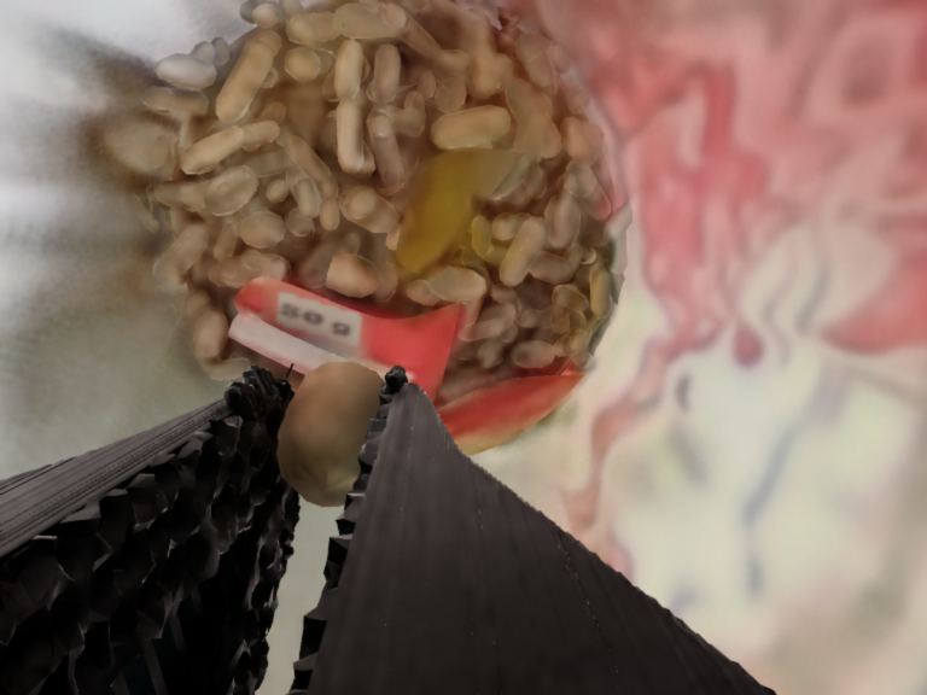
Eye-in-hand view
Along the camera's viewing axis, the beige peanut pod at pixel (x=361, y=270) is 25.4 centimeters out.
Edge to edge, the beige peanut pod at pixel (x=361, y=270) spans 1.8 centimeters.
